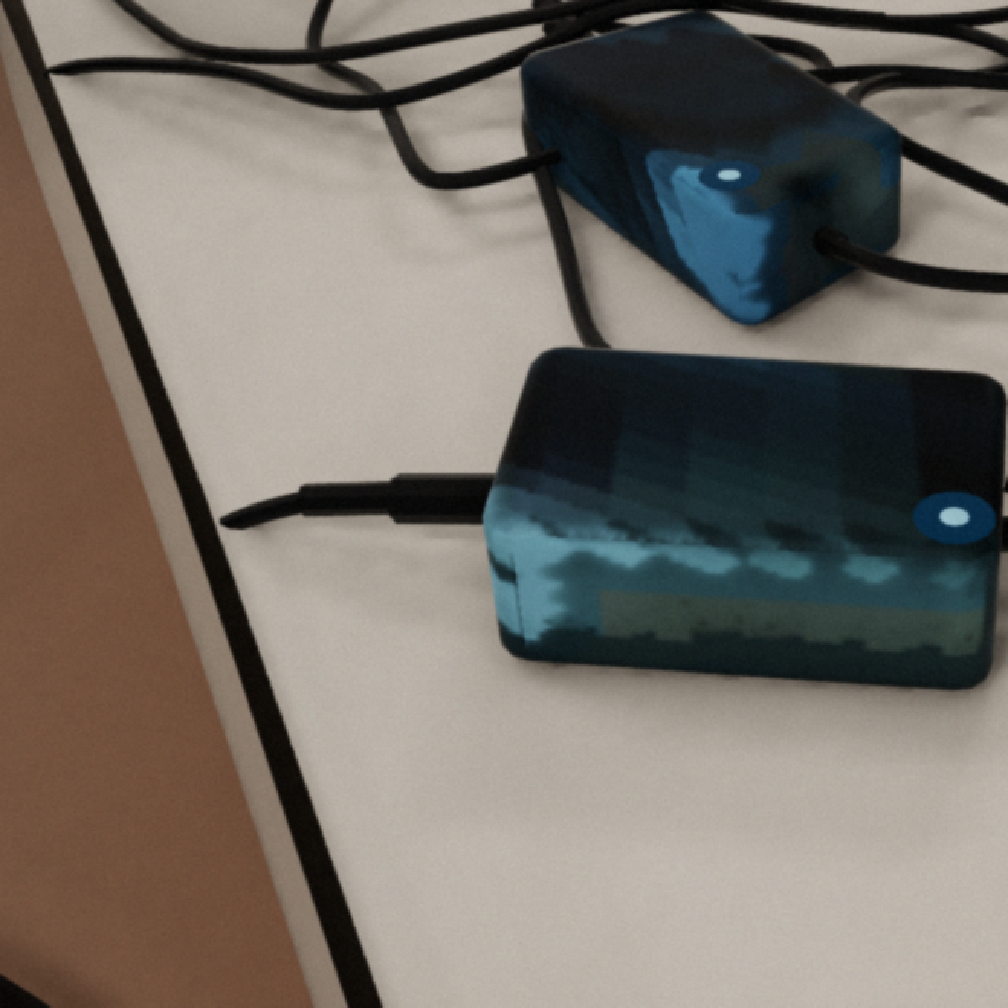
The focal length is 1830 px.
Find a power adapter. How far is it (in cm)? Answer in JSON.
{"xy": [750, 168], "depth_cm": 37.2}
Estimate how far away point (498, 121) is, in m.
0.463
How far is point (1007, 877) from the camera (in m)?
0.261
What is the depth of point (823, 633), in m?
0.285
